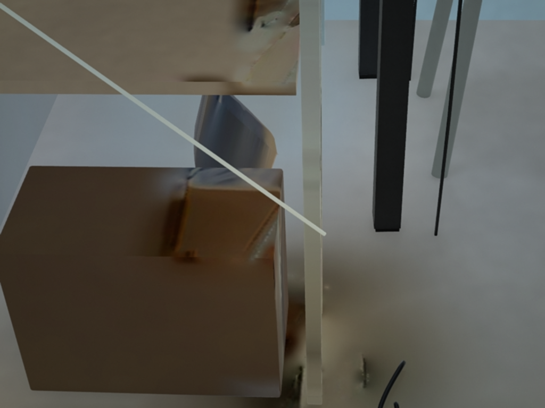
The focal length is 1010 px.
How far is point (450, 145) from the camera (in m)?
1.66
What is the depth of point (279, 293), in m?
1.29
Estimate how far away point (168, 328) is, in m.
1.26
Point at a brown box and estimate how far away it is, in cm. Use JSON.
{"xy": [182, 245], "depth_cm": 120.3}
